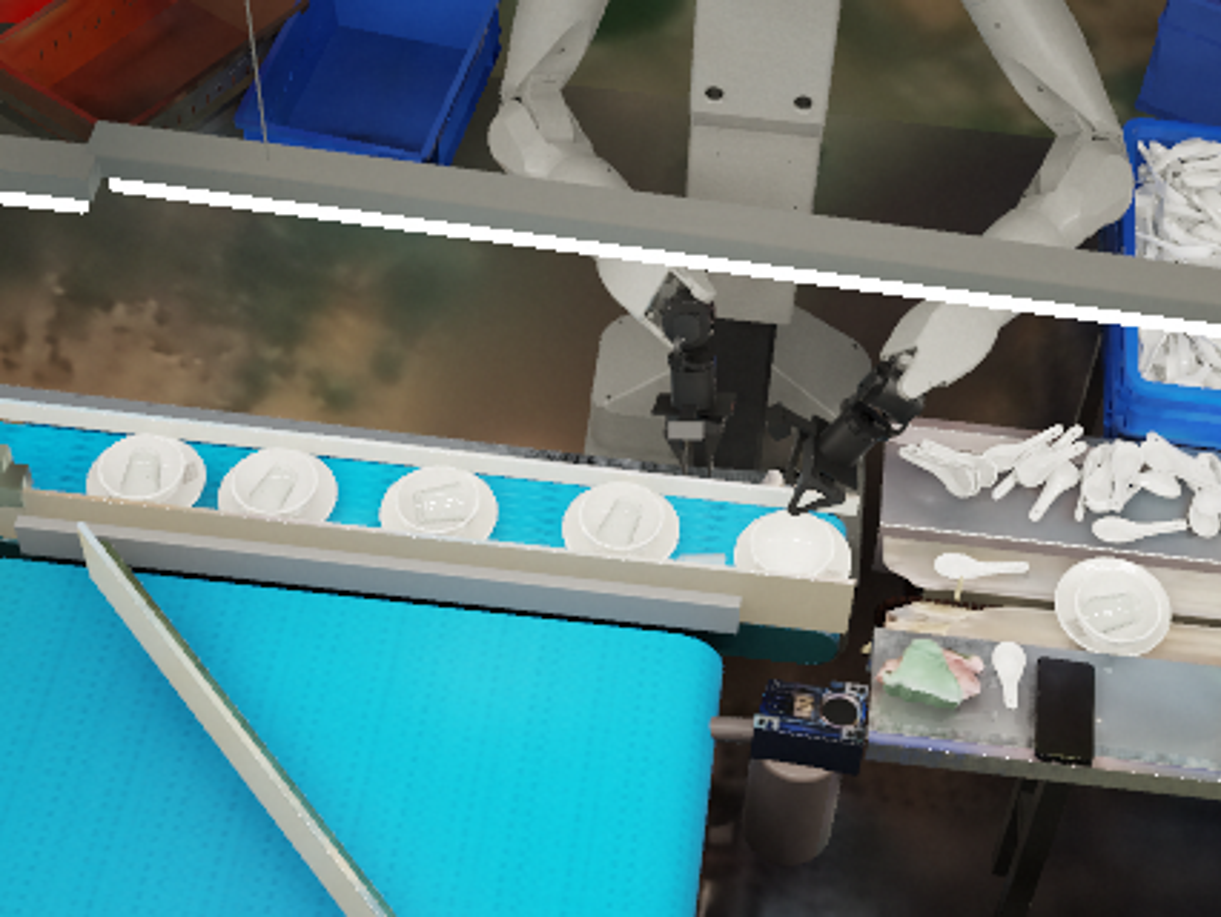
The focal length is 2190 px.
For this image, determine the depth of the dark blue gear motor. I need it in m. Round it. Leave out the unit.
2.8
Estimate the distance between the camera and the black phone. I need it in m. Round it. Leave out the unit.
2.8
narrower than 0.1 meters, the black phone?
yes
